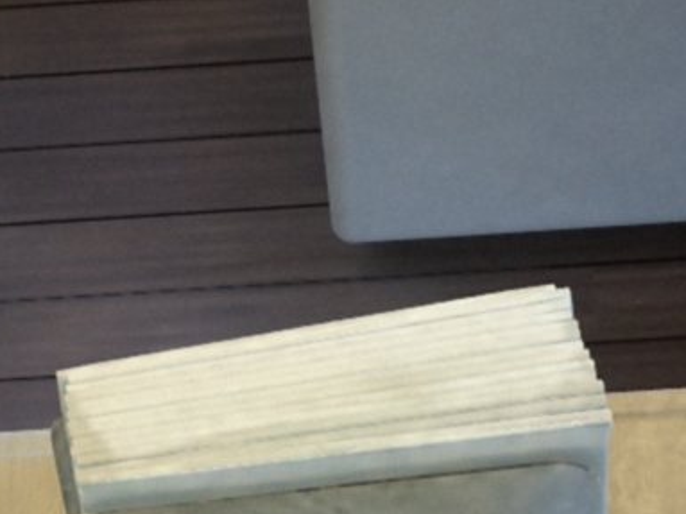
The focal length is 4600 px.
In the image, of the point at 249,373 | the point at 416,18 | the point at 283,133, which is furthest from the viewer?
the point at 283,133

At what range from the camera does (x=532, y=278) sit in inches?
104.11

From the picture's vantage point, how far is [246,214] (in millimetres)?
2689

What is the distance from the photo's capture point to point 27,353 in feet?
8.643

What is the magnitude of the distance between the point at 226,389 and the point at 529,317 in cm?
8.5

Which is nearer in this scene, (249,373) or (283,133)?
(249,373)

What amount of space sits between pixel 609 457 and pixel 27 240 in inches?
49.93

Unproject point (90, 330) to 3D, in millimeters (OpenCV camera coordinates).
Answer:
(-145, 42, 2642)

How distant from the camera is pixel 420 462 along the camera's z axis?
1250 mm

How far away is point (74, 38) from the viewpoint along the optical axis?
2.785 metres

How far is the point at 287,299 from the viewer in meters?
2.646

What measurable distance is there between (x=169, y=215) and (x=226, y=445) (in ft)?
4.754

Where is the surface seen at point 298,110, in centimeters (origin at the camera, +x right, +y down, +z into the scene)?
(-2.7, -8.7, 273.7)

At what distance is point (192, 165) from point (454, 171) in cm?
25.0

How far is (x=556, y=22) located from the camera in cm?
242.3

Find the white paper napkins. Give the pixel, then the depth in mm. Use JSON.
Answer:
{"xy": [470, 350], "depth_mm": 1256}

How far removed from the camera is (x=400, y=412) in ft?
4.083
